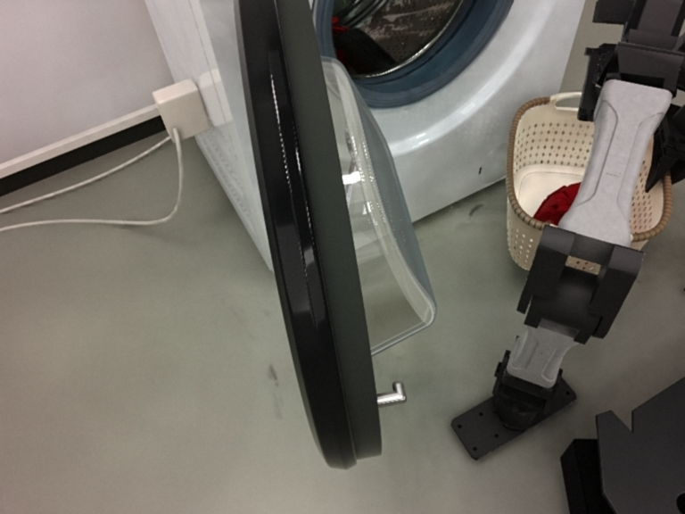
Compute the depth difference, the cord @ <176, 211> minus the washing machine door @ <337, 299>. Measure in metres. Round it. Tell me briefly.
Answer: The gap is 0.72 metres.
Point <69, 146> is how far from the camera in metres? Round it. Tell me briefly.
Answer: Around 1.29 metres.
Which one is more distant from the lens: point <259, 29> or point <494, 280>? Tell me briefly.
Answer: Probably point <494, 280>.
